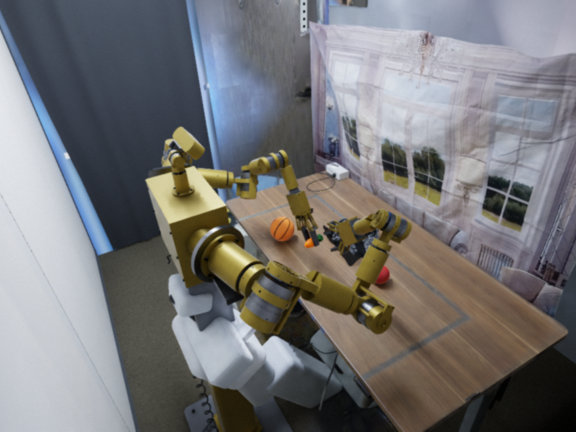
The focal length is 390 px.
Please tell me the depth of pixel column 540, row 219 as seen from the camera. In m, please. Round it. Looks like 1.4 meters.
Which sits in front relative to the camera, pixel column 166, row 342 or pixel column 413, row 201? The closer one is pixel column 413, row 201.
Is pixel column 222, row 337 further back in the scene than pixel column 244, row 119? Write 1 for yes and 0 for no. 0
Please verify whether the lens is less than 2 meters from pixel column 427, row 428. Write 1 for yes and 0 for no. 1
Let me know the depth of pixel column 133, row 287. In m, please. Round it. Around 2.9 meters.
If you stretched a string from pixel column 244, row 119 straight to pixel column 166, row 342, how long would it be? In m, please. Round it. Somewhere around 1.9 meters.
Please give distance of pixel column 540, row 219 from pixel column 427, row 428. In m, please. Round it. Best guess: 0.8 meters.
